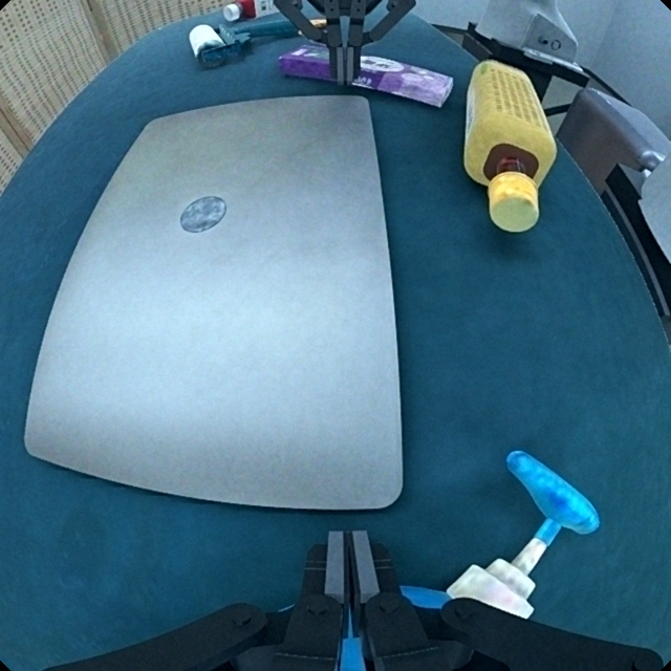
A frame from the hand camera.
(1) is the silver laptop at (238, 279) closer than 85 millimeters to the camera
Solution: No.
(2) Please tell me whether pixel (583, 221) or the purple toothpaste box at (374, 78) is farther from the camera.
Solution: purple toothpaste box at (374, 78)
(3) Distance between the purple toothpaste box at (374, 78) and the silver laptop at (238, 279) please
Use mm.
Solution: 254
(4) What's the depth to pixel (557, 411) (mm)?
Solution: 141
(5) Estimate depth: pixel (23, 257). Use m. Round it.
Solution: 0.19
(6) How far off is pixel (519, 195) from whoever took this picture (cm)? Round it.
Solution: 14
